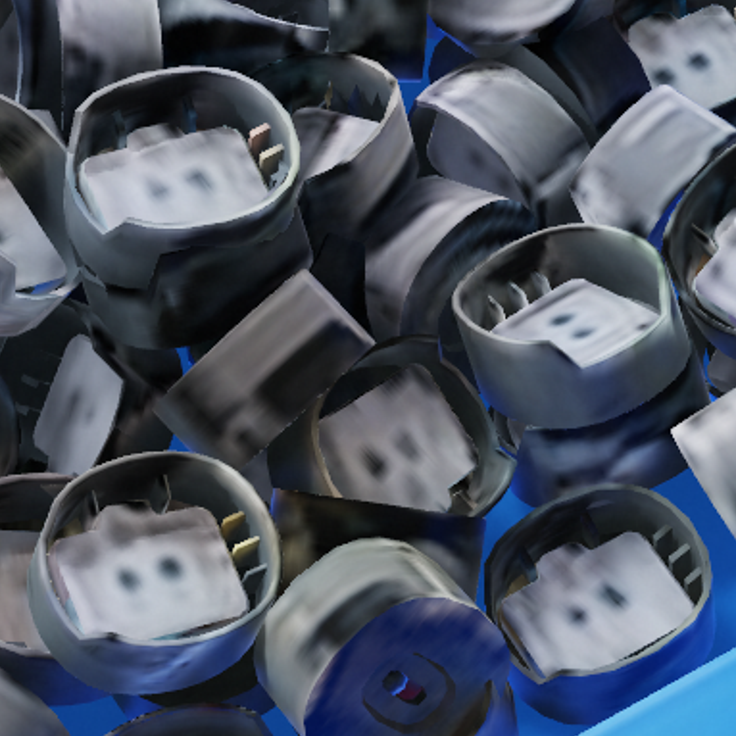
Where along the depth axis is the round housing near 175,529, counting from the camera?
approximately 36.2 centimetres
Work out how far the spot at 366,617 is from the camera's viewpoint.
approximately 34.3 centimetres
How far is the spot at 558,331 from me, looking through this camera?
approximately 38.0 centimetres
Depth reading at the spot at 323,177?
approximately 37.8 centimetres
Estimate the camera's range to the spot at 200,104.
approximately 37.7 centimetres
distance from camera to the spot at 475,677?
approximately 35.6 centimetres
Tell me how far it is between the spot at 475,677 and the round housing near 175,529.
approximately 4.0 centimetres
